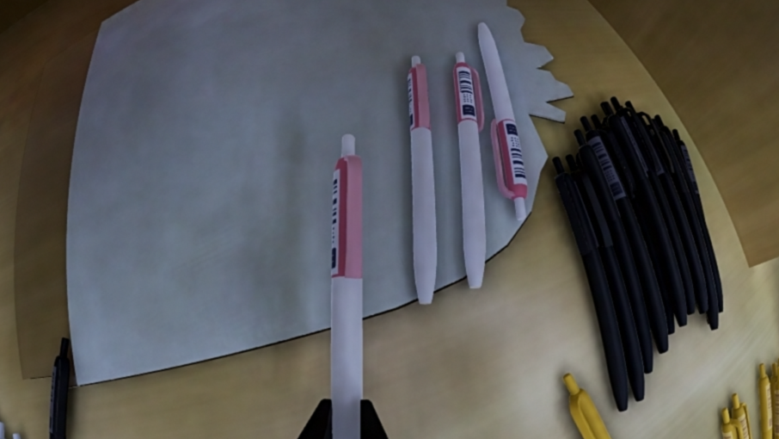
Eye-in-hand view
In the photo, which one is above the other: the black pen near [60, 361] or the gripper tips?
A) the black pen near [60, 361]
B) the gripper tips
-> A
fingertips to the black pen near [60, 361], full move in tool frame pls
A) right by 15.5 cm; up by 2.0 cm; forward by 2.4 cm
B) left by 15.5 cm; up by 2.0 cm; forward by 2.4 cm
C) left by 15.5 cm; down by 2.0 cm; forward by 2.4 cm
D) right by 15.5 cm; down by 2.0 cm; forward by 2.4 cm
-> C
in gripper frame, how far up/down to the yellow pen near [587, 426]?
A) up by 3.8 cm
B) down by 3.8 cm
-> B
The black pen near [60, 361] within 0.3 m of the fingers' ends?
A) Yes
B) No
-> A
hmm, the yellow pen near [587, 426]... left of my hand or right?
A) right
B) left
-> A
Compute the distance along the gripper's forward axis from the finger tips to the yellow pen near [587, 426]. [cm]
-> 0.8 cm
